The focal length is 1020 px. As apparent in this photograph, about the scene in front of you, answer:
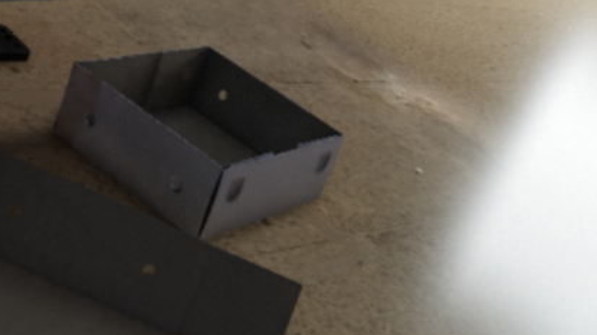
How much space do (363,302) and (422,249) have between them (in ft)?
0.510

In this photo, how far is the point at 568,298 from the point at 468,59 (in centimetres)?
72.7

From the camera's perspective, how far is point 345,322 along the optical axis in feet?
2.940

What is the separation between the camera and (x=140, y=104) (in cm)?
109.3

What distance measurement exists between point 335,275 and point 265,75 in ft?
1.457

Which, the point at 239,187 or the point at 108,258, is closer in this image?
the point at 108,258

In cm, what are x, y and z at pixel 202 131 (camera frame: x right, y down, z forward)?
(-10.5, -3.9, 111.8)

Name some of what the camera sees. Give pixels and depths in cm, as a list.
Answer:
- open box (176, 95): 113.2 cm

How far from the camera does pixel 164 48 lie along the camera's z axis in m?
1.293

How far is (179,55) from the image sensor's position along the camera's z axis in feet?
3.584

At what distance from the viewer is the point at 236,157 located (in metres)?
1.094

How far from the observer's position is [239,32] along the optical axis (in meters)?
1.445

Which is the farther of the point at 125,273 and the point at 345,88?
the point at 345,88

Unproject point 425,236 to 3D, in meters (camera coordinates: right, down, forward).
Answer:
(0.136, 0.074, 1.097)

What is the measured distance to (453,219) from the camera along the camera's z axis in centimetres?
116.1

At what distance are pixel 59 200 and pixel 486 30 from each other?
4.278 feet

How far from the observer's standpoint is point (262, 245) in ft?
3.148

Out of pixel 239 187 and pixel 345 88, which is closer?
pixel 239 187
